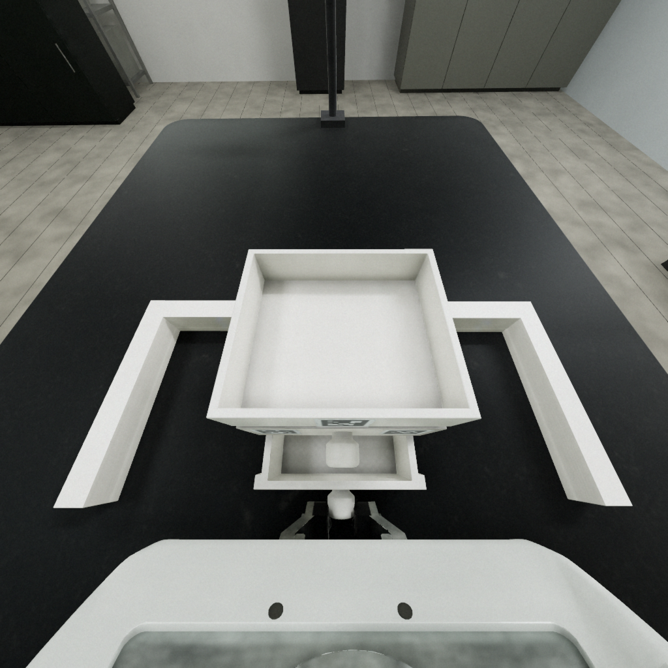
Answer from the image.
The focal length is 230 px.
Question: How wide is the white drawer cabinet near x=347, y=330, for grasping purposes? Roughly is fine.
Answer: about 11 cm

Question: Depth of the white drawer cabinet near x=347, y=330 from the viewer? Roughly is fine.
Answer: about 14 cm

